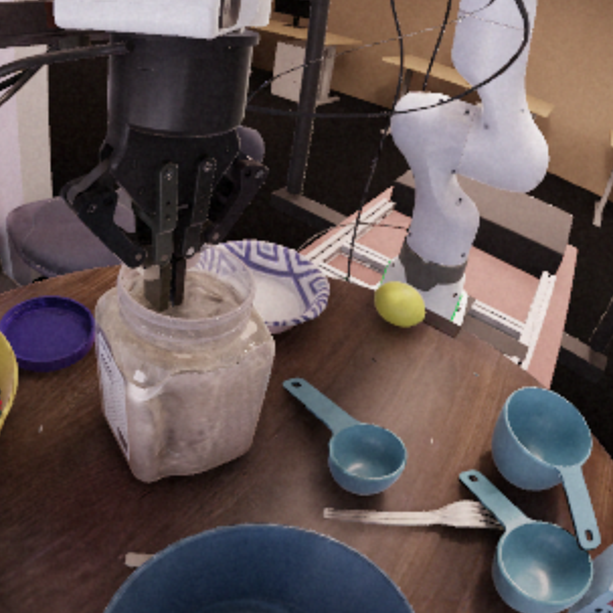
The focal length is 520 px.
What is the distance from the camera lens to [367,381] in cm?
49.4

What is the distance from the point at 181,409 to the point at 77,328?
204 mm

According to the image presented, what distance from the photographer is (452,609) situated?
1.062 feet

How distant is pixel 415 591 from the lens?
0.332m

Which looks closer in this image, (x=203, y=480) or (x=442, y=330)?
(x=203, y=480)

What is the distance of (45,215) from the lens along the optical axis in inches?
67.56

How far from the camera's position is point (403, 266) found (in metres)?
0.857

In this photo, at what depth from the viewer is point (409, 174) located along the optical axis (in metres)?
1.364

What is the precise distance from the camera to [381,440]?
41.1 cm

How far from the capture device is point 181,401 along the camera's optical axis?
31.2 centimetres

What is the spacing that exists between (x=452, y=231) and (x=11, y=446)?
2.195ft

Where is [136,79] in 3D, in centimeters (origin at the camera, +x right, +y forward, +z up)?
(-7.6, 21.3, 10.5)

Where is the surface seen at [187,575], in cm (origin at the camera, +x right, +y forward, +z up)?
(-6.3, 27.2, -16.1)

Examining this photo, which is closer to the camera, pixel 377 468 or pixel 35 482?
pixel 35 482

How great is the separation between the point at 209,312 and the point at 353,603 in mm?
213

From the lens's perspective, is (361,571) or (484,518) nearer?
(361,571)

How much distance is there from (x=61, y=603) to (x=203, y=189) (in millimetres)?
276
